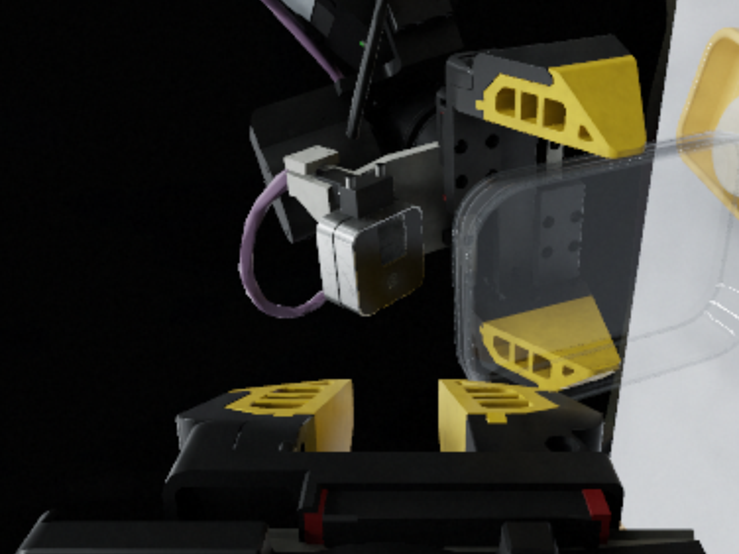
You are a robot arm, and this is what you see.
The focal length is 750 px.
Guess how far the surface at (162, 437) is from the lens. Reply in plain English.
I'd estimate 1453 millimeters.
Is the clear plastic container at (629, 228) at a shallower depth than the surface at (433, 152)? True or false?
true
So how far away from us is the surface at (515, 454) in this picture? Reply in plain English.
The surface at (515, 454) sits about 116 millimeters away.
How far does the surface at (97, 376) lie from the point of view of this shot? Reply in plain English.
Approximately 1400 millimeters.
